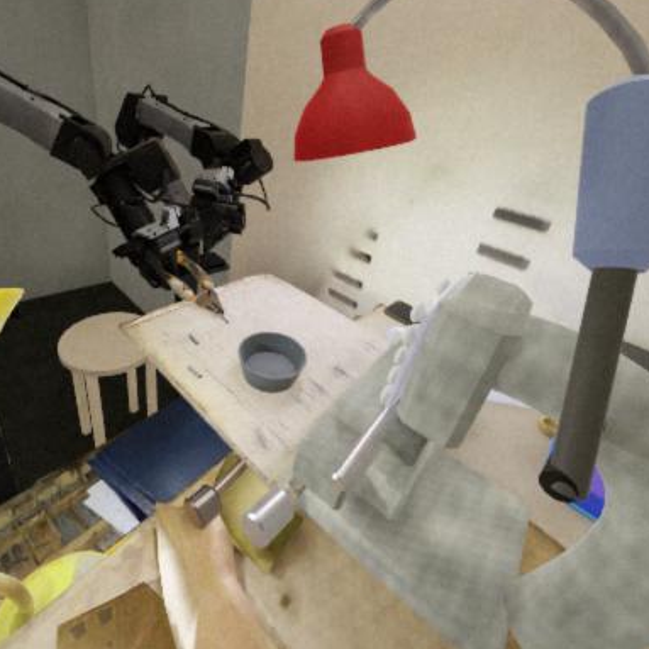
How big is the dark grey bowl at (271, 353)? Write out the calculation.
True size ≈ 8.9 cm
Edges: (240, 362), (306, 362)
Apparent size = 306 - 240 = 66 px
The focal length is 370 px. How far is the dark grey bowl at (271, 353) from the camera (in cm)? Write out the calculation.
Distance = focal length · true size / apparent size = 370 · 8.9 / 66 = 49.9 cm
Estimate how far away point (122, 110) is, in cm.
81.8
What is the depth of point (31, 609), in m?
0.363
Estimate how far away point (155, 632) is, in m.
0.321
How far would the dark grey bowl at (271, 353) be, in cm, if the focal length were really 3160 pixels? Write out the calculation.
Distance = focal length · true size / apparent size = 3160 · 8.9 / 66 = 426.1 cm
